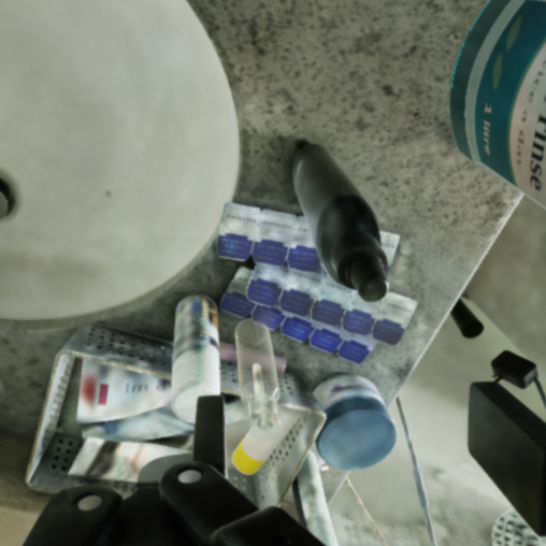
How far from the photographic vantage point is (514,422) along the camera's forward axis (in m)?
0.14

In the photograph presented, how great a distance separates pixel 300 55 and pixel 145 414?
32.4cm

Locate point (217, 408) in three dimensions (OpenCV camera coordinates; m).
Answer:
(-0.015, 0.035, 0.148)

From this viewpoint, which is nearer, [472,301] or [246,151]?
[246,151]

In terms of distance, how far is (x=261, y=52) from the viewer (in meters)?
0.40

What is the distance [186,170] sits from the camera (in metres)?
0.52

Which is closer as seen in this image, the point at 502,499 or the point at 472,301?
the point at 502,499

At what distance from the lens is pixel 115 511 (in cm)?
10.3

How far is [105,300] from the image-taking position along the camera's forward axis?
1.701ft

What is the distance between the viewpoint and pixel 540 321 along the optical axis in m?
1.06

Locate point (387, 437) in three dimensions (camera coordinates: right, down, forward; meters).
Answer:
(0.099, 0.144, 0.520)

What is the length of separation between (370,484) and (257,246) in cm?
39.2

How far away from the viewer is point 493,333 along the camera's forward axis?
1299 mm

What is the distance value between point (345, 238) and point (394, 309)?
198mm

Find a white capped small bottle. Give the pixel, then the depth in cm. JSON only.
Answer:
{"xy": [204, 330], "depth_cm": 43.9}

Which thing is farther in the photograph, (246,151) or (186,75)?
(186,75)

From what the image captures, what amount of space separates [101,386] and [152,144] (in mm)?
229

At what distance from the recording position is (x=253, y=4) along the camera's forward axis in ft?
1.26
